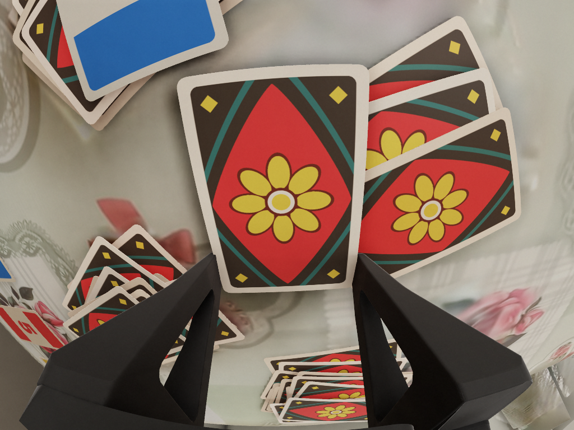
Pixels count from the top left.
the depth at the cards seen at (293, 388)? In cm, please.
18.2 cm or so.
Depth to the card seen at (43, 335), please. In cm, please.
It's about 18.1 cm away.
Depth of the spot at pixel (480, 142) from the viewer? In cm, please.
8.9 cm, roughly.
What's the spatial distance between the cards seen at (293, 388) and the card seen at (43, 335)? In cm, please.
About 21.4 cm apart.
